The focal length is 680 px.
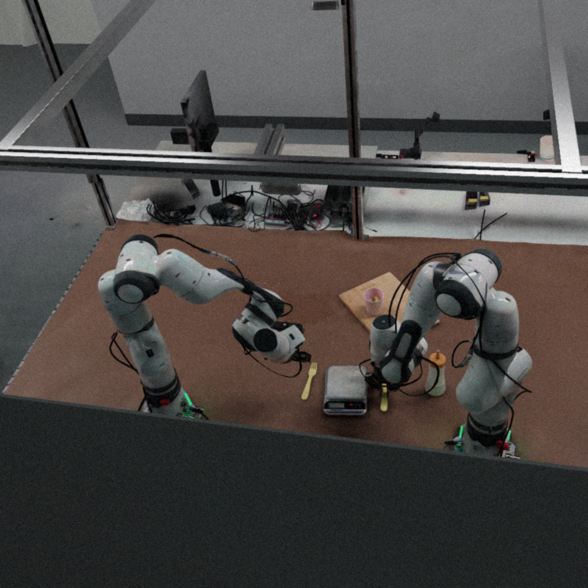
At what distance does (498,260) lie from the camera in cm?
175.9

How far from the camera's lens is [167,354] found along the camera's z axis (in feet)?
6.812

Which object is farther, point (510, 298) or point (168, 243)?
point (168, 243)

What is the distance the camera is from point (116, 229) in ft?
10.348

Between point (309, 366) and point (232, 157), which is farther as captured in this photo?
point (309, 366)

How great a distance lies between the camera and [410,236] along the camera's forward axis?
114.68 inches

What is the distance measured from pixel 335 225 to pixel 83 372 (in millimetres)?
1247

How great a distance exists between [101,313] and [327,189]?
43.73 inches

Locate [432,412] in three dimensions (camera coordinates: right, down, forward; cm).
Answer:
(46.0, 39.3, 226.9)

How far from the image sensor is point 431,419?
2.248 meters

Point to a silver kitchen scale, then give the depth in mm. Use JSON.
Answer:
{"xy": [341, 382], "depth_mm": 2349}

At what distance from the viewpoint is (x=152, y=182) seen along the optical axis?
3.430 meters

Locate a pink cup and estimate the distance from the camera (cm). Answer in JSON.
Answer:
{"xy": [370, 306], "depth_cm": 254.2}

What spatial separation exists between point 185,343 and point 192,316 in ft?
0.477

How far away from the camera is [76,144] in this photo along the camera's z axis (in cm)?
286.8

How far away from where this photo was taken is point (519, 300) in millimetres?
2594

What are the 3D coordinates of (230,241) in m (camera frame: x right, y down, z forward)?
(-0.281, -0.233, 3.016)

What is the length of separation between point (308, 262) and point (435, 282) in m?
1.132

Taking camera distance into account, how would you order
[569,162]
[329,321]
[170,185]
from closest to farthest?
[569,162] → [329,321] → [170,185]
